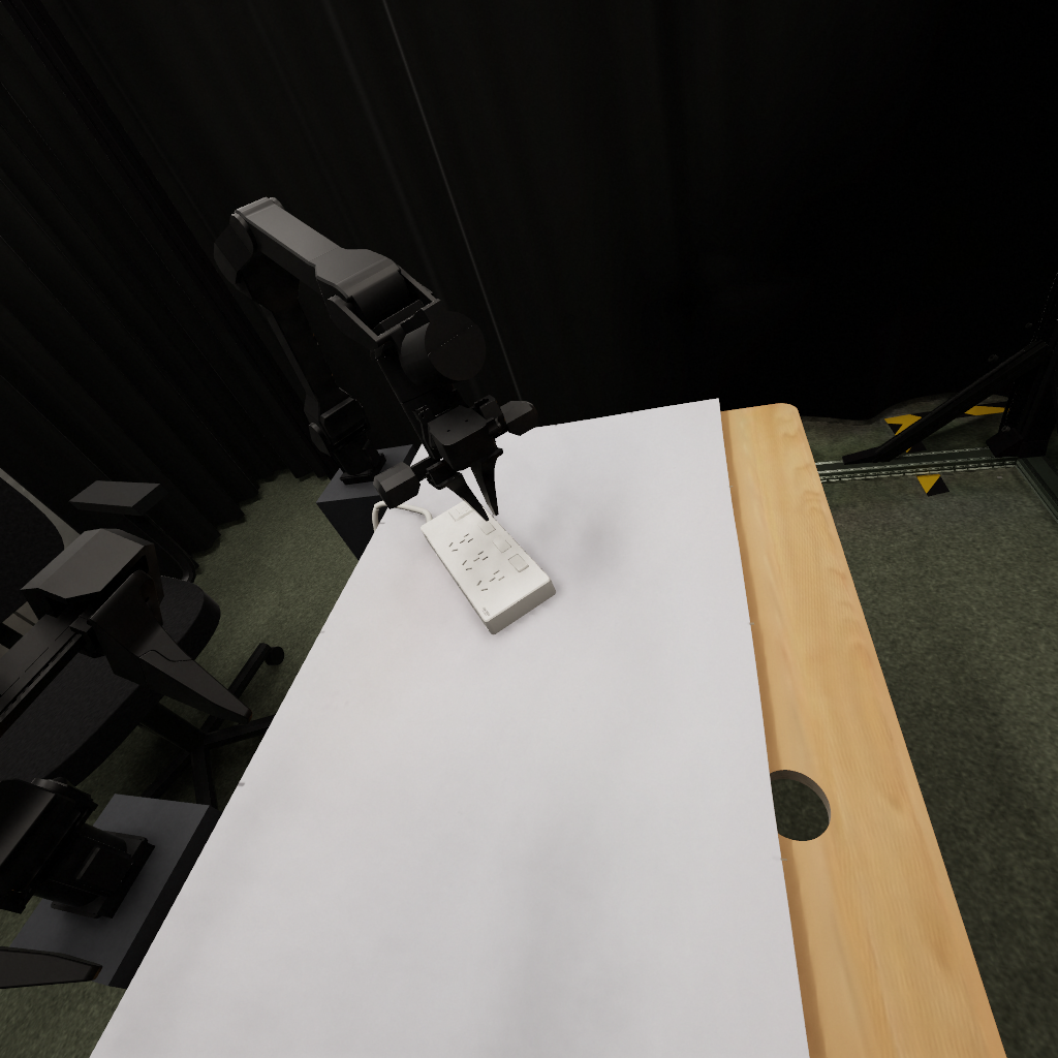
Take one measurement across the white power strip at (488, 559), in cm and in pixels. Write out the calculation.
True span ≈ 8.8 cm
Endpoints: (455, 582), (515, 541)
Apparent span = √((515 - 455)² + (582 - 541)²) = 73 px
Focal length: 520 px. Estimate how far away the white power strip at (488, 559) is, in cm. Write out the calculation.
Depth = focal length × true span / apparent span = 520 × 8.8 / 73 = 62.7 cm
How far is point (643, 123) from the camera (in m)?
1.33
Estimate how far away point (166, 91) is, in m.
1.44
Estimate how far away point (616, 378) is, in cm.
178.7
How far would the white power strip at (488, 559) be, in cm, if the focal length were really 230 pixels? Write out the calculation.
Depth = focal length × true span / apparent span = 230 × 8.8 / 73 = 27.7 cm
